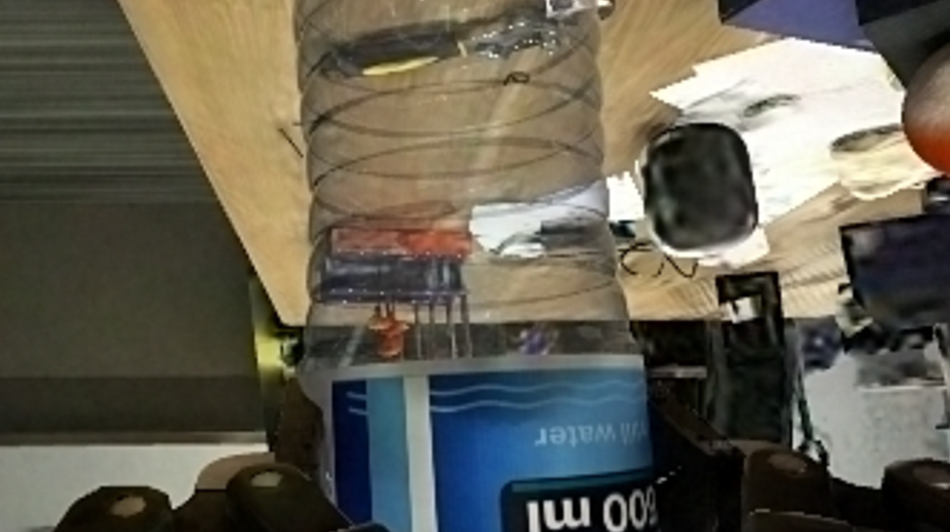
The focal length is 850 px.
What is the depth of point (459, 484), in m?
0.131
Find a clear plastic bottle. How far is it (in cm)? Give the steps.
Pixel: (462, 138)
Endpoints: (309, 240), (609, 205)
Size in the image = sqrt((609 - 309)^2 + (240 - 205)^2) = 302 px
Physical size: about 5.5 cm
Depth = focal length * physical size / size in the image = 850 * 5.5 / 302 = 15.5 cm
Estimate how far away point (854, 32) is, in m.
0.424
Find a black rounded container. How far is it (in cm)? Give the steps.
Pixel: (713, 218)
Endpoints: (686, 123), (708, 253)
Size in the image = sqrt((708 - 686)^2 + (253 - 123)^2) = 132 px
Physical size: about 11.7 cm
Depth = focal length * physical size / size in the image = 850 * 11.7 / 132 = 75.3 cm
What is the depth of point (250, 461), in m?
0.136
